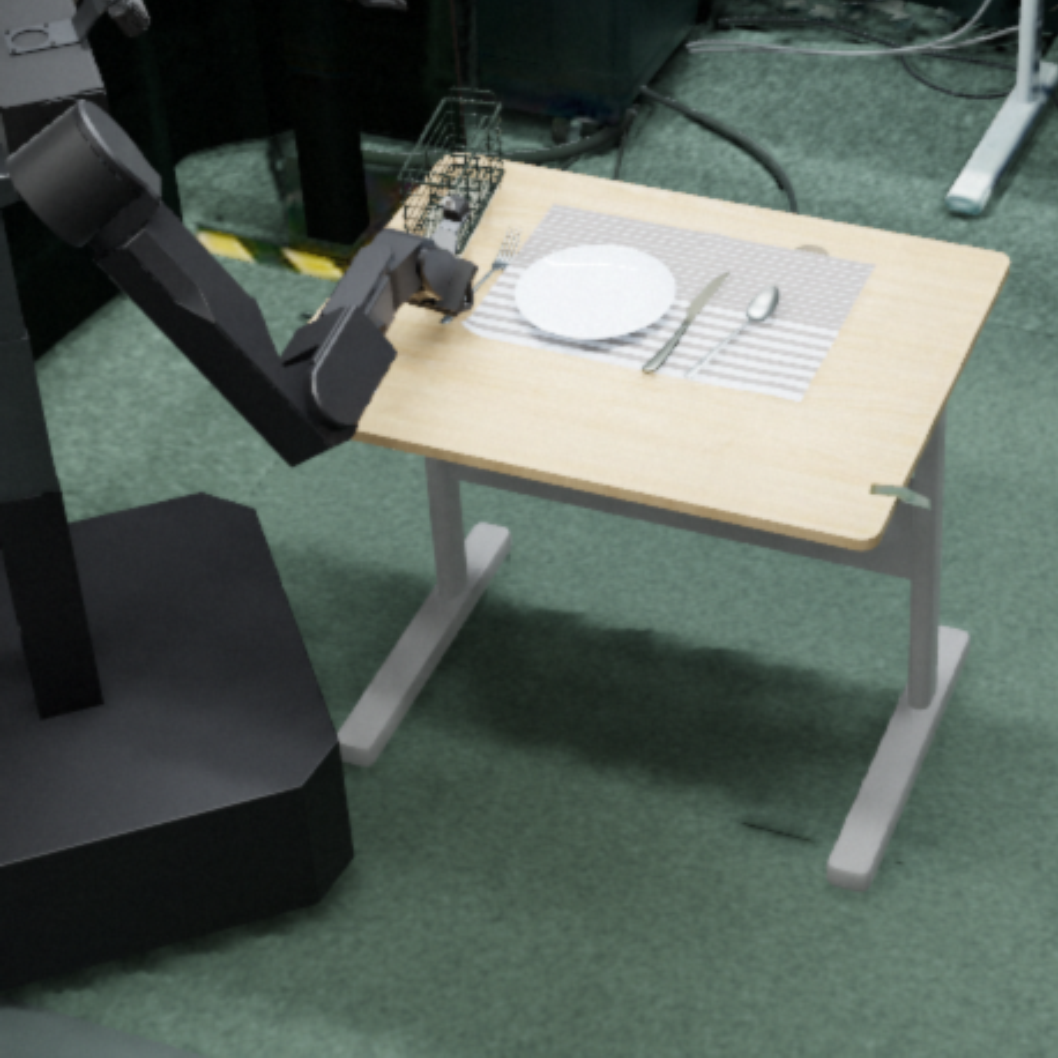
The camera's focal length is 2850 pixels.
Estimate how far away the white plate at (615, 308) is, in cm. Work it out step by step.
Real size ≈ 19.9 cm
Edge pixels: (515, 292), (673, 292)
Size in pixels = 673 - 515 = 158 px
Distance = focal length · real size / size in pixels = 2850 · 19.9 / 158 = 359.0 cm
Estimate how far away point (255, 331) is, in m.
3.096
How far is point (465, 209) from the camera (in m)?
3.501
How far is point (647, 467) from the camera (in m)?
3.327
